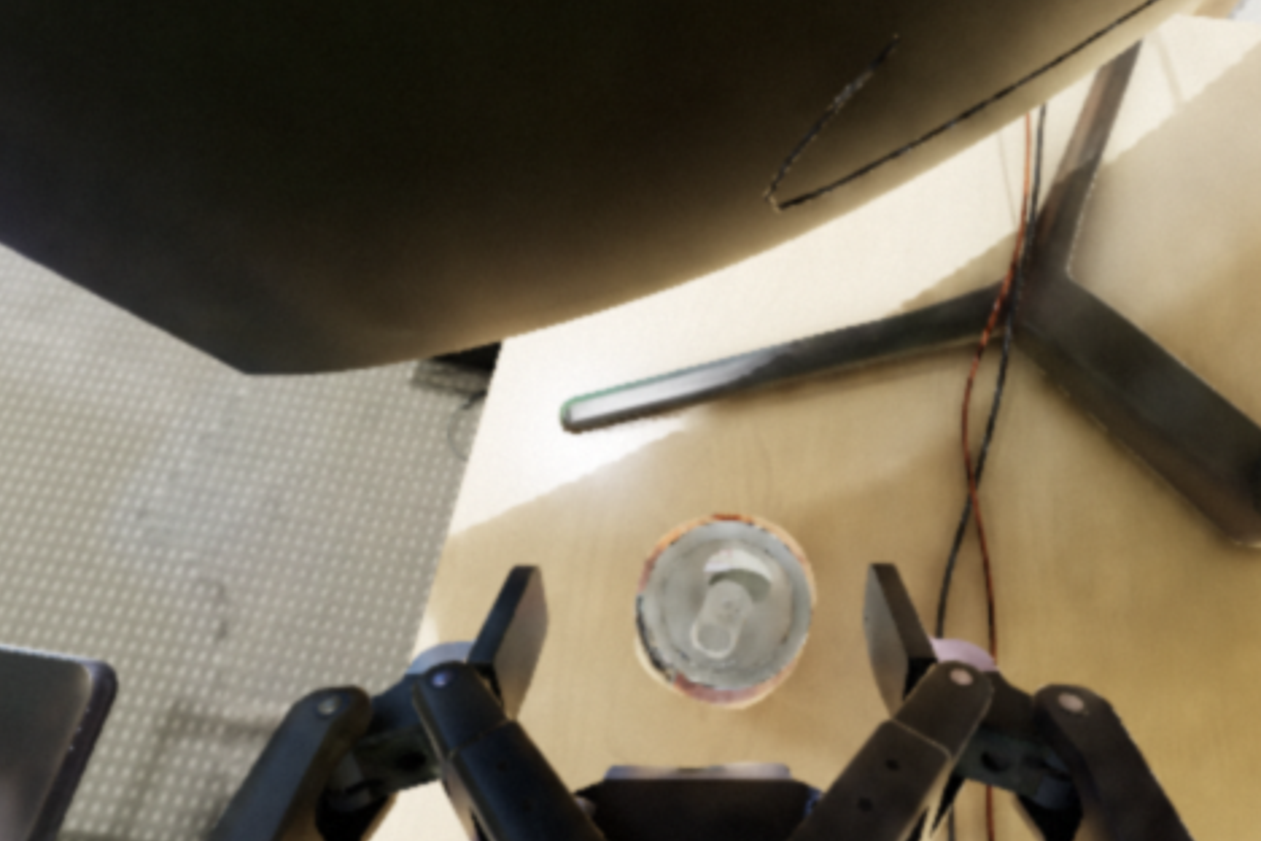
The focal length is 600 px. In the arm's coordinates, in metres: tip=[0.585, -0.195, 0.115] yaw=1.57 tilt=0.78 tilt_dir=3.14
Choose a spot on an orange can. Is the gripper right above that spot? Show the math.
Orange can: at (701, 613)
Spot straight below the gripper: (706, 580)
Gap right in the image ≈ -0.002 m
Gap up in the image ≈ -0.010 m
Image right, in the arm's axes = (cos(yaw), sin(yaw)) = (cos(1.57), sin(1.57)) = (0.001, 1.000)
Image up, in the arm's axes = (-sin(yaw), cos(yaw)) = (-1.000, 0.001)
Move = gap right · image right + gap up · image up = -0.002 · (0.001, 1.000) + (-0.010) · (-1.000, 0.001) = (0.010, -0.002) m
New position = tip + move = (0.585, -0.195) + (0.010, -0.002) = (0.595, -0.197) m
Distance to move = √(0.010² + (-0.002)²) = 0.010 m
Lined up (within 0.02 m)? 0.010 < 0.02, so yes
